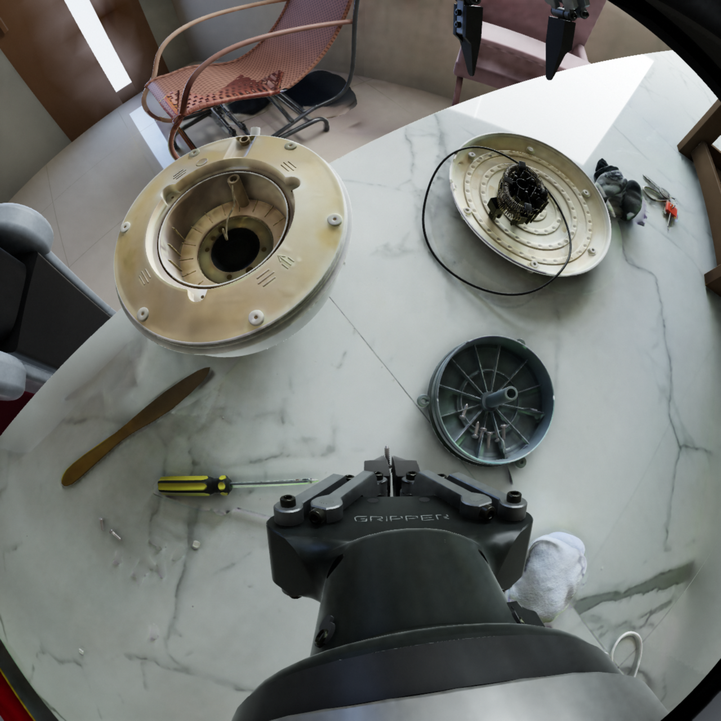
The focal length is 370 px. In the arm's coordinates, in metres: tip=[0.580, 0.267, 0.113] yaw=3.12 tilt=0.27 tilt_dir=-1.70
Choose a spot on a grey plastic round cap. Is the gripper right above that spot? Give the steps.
Grey plastic round cap: pixel (490, 372)
Going straight down, the gripper lands at: (380, 454)
Error right in the picture ≈ 0.098 m
Error up in the picture ≈ 0.069 m
Picture right, in the arm's axes = (cos(yaw), sin(yaw)) = (cos(3.12), sin(3.12)) = (-1.000, 0.022)
Picture up, in the arm's axes = (-sin(yaw), cos(yaw)) = (-0.022, -1.000)
Move = error right × picture right + error up × picture up = 0.098 × (-1.000, 0.022) + 0.069 × (-0.022, -1.000) = (-0.100, -0.067) m
New position = tip + move = (0.580, 0.267) + (-0.100, -0.067) = (0.480, 0.200) m
Distance to move = √((-0.100)² + (-0.067)²) = 0.120 m
Lined up (within 0.02 m)? 0.120 ≥ 0.02, so no
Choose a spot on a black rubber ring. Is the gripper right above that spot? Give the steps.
Black rubber ring: pixel (486, 290)
Going straight down, the gripper lands at: (380, 454)
Error right in the picture ≈ 0.100 m
Error up in the picture ≈ 0.145 m
Picture right, in the arm's axes = (cos(yaw), sin(yaw)) = (cos(3.12), sin(3.12)) = (-1.000, 0.022)
Picture up, in the arm's axes = (-sin(yaw), cos(yaw)) = (-0.022, -1.000)
Move = error right × picture right + error up × picture up = 0.100 × (-1.000, 0.022) + 0.145 × (-0.022, -1.000) = (-0.103, -0.143) m
New position = tip + move = (0.580, 0.267) + (-0.103, -0.143) = (0.477, 0.124) m
Distance to move = √((-0.103)² + (-0.143)²) = 0.176 m
Lined up (within 0.02 m)? 0.176 ≥ 0.02, so no
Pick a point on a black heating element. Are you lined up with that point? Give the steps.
Black heating element: pixel (529, 204)
Going straight down, the gripper lands at: (380, 454)
Error right in the picture ≈ 0.139 m
Error up in the picture ≈ 0.218 m
Picture right, in the arm's axes = (cos(yaw), sin(yaw)) = (cos(3.12), sin(3.12)) = (-1.000, 0.022)
Picture up, in the arm's axes = (-sin(yaw), cos(yaw)) = (-0.022, -1.000)
Move = error right × picture right + error up × picture up = 0.139 × (-1.000, 0.022) + 0.218 × (-0.022, -1.000) = (-0.144, -0.215) m
New position = tip + move = (0.580, 0.267) + (-0.144, -0.215) = (0.436, 0.052) m
Distance to move = √((-0.144)² + (-0.215)²) = 0.259 m
Lined up (within 0.02 m)? 0.259 ≥ 0.02, so no
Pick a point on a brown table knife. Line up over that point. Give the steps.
Brown table knife: pixel (74, 475)
Going straight down, the gripper lands at: (380, 454)
Error right in the picture ≈ -0.311 m
Error up in the picture ≈ -0.045 m
Picture right, in the arm's axes = (cos(yaw), sin(yaw)) = (cos(3.12), sin(3.12)) = (-1.000, 0.022)
Picture up, in the arm's axes = (-sin(yaw), cos(yaw)) = (-0.022, -1.000)
Move = error right × picture right + error up × picture up = -0.311 × (-1.000, 0.022) + (-0.045) × (-0.022, -1.000) = (0.312, 0.038) m
New position = tip + move = (0.580, 0.267) + (0.312, 0.038) = (0.892, 0.305) m
Distance to move = √(0.312² + 0.038²) = 0.314 m
Lined up to begin with (within 0.02 m)? 0.314 ≥ 0.02, so no
